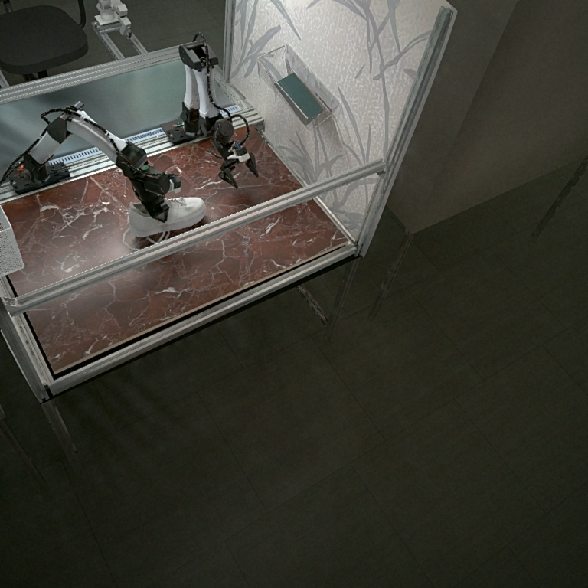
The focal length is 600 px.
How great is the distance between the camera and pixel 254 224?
2.209 meters

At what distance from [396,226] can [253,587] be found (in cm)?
197.8

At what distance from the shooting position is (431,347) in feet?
9.571

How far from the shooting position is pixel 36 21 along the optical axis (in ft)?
10.418

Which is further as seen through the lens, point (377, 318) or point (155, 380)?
point (377, 318)

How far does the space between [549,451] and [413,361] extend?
2.329 feet

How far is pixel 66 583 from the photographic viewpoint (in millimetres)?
2144

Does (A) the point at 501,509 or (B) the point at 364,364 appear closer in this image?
(A) the point at 501,509

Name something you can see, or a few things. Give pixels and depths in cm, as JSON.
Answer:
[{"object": "clear plastic bin", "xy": [270, 66], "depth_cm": 222.8}, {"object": "white mesh basket", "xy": [6, 227], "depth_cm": 171.2}, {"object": "white shoe", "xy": [194, 212], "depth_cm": 210.7}]

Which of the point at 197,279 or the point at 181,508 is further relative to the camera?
the point at 181,508

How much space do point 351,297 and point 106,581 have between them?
1642 mm

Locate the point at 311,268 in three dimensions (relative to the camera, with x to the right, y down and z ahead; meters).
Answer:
(0.065, -0.092, 2.158)

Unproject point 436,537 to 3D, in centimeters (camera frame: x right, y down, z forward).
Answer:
(56.7, 97.4, 240.5)

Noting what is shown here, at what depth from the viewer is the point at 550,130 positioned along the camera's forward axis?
2360mm

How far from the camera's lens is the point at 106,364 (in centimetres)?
183.5

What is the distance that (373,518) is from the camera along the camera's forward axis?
7.923 ft

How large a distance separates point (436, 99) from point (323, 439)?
1440mm

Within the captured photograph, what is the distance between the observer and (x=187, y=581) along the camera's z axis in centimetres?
219.8
